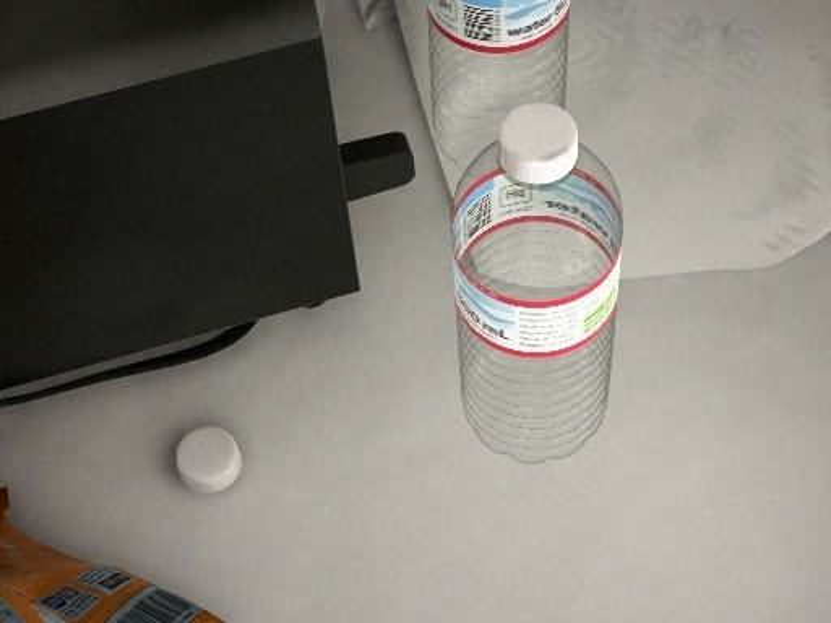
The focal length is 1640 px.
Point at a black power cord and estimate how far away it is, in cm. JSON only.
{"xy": [83, 382], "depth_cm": 71.1}
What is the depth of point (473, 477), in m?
0.699
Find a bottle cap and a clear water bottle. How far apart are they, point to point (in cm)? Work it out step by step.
Bottle cap: pixel (208, 469), depth ≈ 69.5 cm
Clear water bottle: pixel (552, 310), depth ≈ 58.7 cm
Difference in the image plane ≈ 15.3 cm
Depth difference = 69.5 - 58.7 = 10.8 cm
Distance = √(difference in the image plane² + depth difference²) = √(15.3² + 10.8²) = 18.7 cm
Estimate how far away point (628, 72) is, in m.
0.806
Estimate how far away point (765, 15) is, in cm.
80.9
